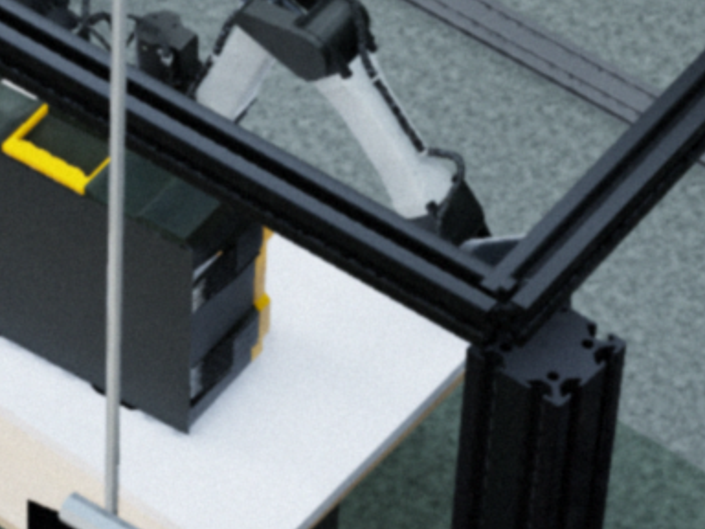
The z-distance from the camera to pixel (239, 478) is four hundred forty-five centimetres.
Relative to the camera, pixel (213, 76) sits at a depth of four hundred sixty-one centimetres.
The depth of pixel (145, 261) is four hundred thirty-two centimetres.
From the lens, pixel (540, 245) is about two hundred seventy-nine centimetres away.
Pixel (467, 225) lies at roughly four hundred fifty-six centimetres from the camera.
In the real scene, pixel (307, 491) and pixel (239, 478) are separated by eight centimetres, point to point.
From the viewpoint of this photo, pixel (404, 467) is five hundred twenty-four centimetres away.
